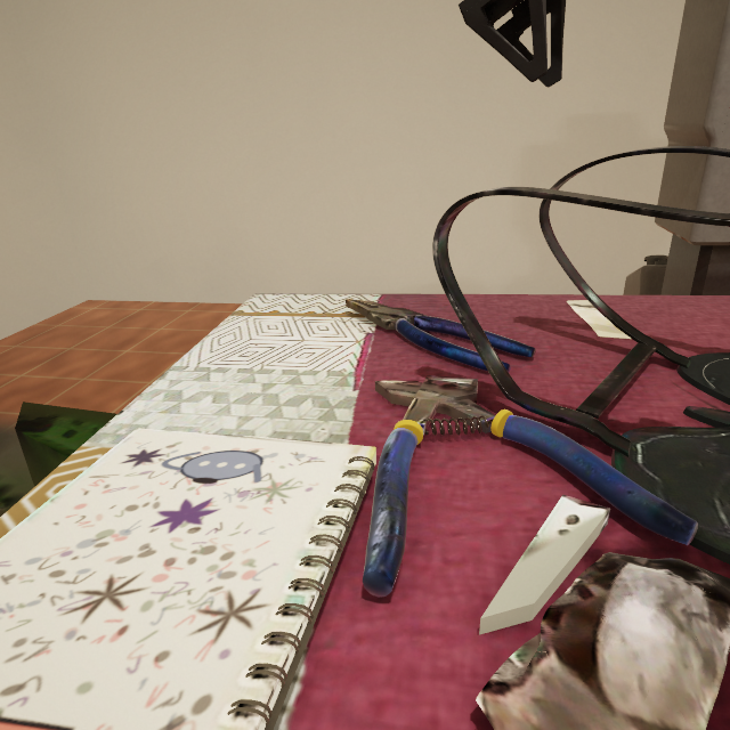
Relative to the camera, the blue handled pliers at (396, 457) is deeper than point (658, 595) by 10 cm.
Relative to the camera, point (106, 501) is deeper than point (142, 609) by 6 cm.
Relative to the camera, point (710, 208) is deeper than point (165, 729) by 46 cm.
Point (57, 597) has a depth from the camera of 21 cm.
Point (114, 642) has a depth from the camera of 19 cm.
The actual distance between point (710, 208) and the blue handled pliers at (396, 457) is close to 56 cm.
The distance from point (57, 597) to point (142, 609) is 4 cm.
The distance from point (165, 729) to point (658, 595) is 17 cm.
